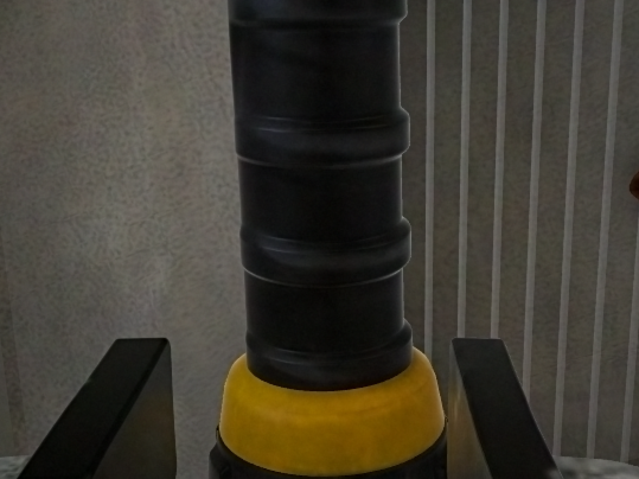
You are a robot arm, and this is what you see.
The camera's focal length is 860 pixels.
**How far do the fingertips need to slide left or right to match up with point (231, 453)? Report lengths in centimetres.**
2.5 centimetres to the left

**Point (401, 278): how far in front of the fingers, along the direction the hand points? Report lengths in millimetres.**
102 millimetres

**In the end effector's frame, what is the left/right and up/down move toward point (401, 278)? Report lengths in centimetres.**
1.8 centimetres to the right; 1.7 centimetres down

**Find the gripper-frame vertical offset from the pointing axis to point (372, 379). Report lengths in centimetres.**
3.8 centimetres down

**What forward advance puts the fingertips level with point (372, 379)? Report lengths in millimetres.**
87 millimetres

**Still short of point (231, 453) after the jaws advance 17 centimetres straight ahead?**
nope

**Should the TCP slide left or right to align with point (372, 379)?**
right

